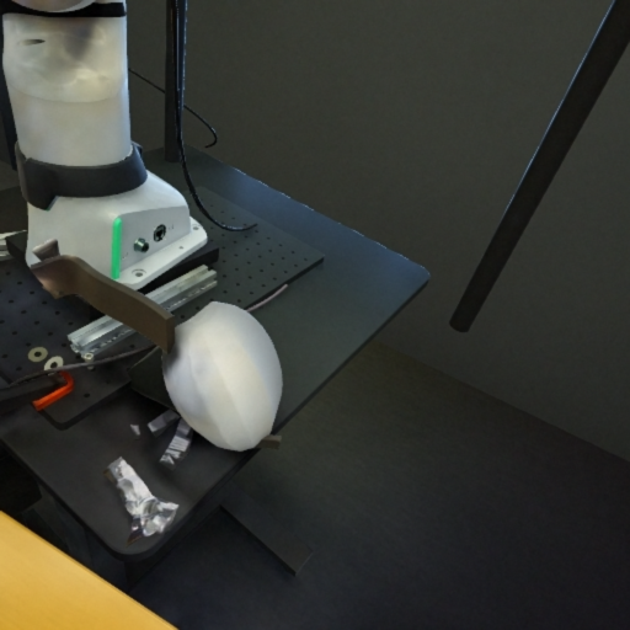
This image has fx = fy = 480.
Question: Which one is closer up, the white rounded gadget at (224, 405) or the spot at pixel (516, 530)?
Answer: The white rounded gadget at (224, 405)

Question: Which is the far one, the spot at pixel (68, 626) or the spot at pixel (592, 102)?
Answer: The spot at pixel (592, 102)

Question: In this picture, how far from the camera is the spot at pixel (288, 302)?
Answer: 0.689 m

Question: Check if the spot at pixel (129, 262) is closer to camera than the spot at pixel (410, 404). Yes or no?
Answer: Yes

Question: The spot at pixel (228, 512) — depth?
Answer: 1.332 m

Question: Please compute the straight-line distance between the white rounded gadget at (224, 405) and the spot at pixel (516, 530).
Answer: 1.509 m

